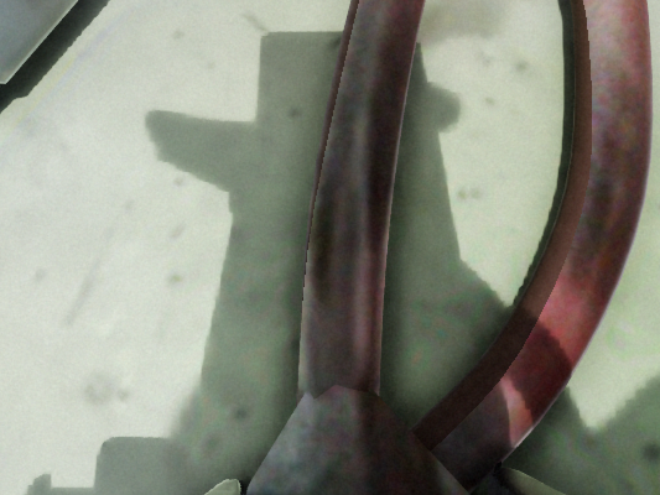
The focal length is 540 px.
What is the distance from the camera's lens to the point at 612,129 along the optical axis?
89 mm

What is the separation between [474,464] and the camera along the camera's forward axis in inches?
3.06

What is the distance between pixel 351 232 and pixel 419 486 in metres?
0.037

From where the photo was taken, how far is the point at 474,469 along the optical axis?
0.078 metres

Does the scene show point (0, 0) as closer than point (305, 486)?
No

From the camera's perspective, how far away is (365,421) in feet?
0.246

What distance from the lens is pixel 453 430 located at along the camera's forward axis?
7.9cm

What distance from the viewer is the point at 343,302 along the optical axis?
0.077m

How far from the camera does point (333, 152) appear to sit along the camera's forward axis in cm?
8.2

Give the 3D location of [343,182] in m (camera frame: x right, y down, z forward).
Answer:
(0.002, -0.010, 0.080)

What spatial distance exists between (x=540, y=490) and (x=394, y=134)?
0.054m

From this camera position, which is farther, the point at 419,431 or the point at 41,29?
the point at 41,29

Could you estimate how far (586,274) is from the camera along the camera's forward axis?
8.3 centimetres

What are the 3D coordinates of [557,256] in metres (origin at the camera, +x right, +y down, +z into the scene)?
(0.037, 0.001, 0.086)

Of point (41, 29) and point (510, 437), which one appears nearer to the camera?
point (510, 437)
